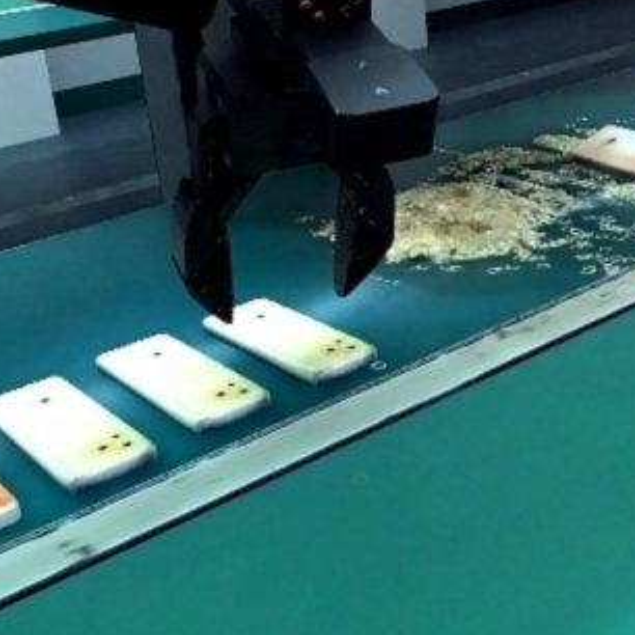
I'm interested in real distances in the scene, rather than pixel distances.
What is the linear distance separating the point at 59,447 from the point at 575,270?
362 millimetres

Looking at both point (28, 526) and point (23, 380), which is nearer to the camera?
point (28, 526)

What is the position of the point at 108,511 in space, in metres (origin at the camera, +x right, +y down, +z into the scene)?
(-0.097, 0.091, 0.527)

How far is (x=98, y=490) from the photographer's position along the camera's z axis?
546mm

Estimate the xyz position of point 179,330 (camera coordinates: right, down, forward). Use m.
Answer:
(-0.088, 0.009, 0.717)

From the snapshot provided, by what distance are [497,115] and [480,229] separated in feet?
1.291

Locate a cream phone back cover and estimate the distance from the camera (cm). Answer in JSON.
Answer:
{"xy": [142, 372], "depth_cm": 64.6}

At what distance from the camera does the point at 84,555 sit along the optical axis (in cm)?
49.6

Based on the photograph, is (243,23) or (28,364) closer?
(243,23)

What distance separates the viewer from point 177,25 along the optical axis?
48.4 centimetres

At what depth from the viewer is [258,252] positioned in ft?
2.760

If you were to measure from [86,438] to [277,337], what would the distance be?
0.466 feet

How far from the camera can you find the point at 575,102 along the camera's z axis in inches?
46.42

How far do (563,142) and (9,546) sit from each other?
68.5 centimetres

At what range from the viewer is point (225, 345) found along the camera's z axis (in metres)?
0.689

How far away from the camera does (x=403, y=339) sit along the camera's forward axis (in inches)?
26.36

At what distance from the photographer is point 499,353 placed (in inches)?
25.06

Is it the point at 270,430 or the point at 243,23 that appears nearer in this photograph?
the point at 243,23
